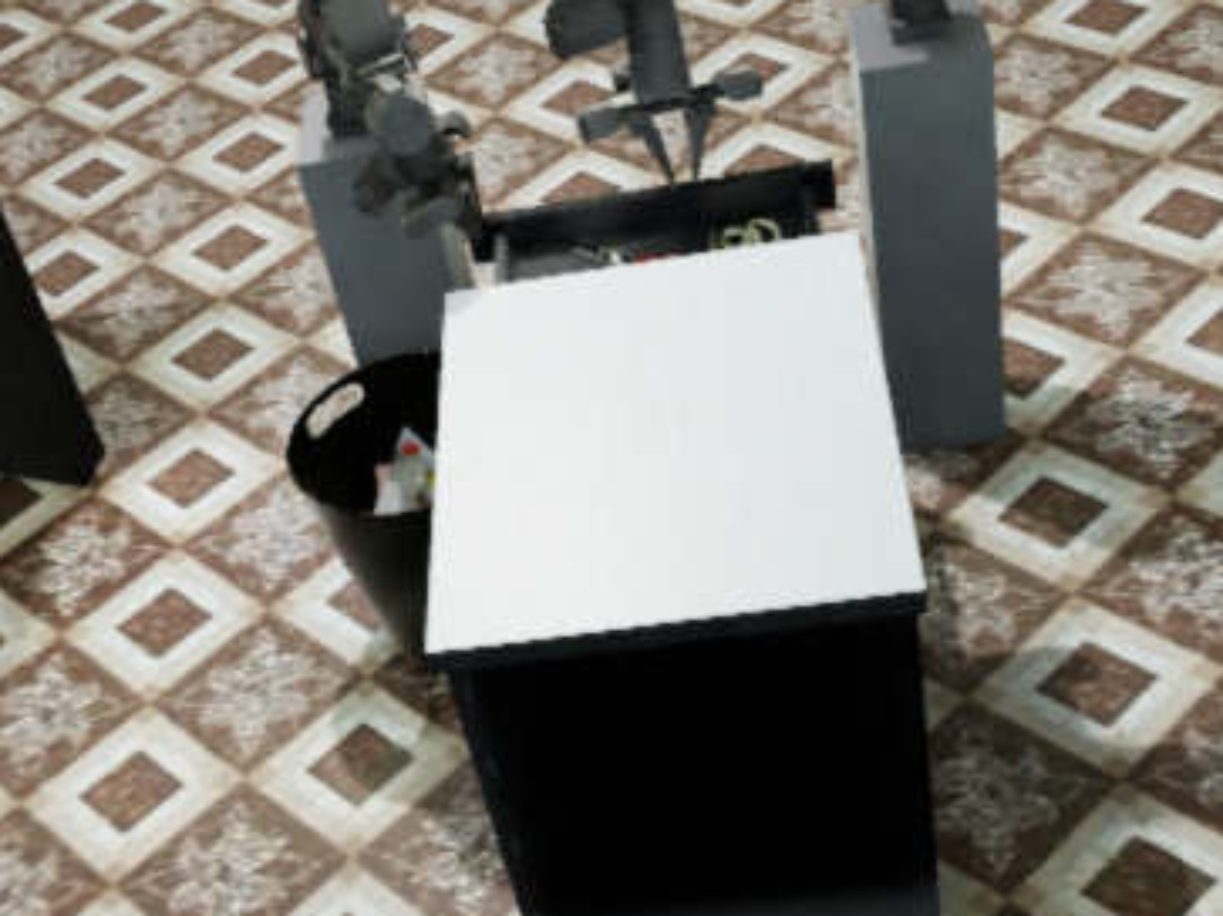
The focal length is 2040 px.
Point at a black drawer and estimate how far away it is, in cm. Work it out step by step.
Location: (688, 223)
Edge pixels: (471, 253), (835, 194)
Size in the image = √((835 - 471)² + (253 - 194)²) = 369 px
Actual size ≈ 38.6 cm
Depth = focal length · actual size / size in the image = 2040 · 38.6 / 369 = 213.4 cm
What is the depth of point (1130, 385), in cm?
253.8
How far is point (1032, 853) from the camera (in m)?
2.074
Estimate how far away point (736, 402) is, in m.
1.810
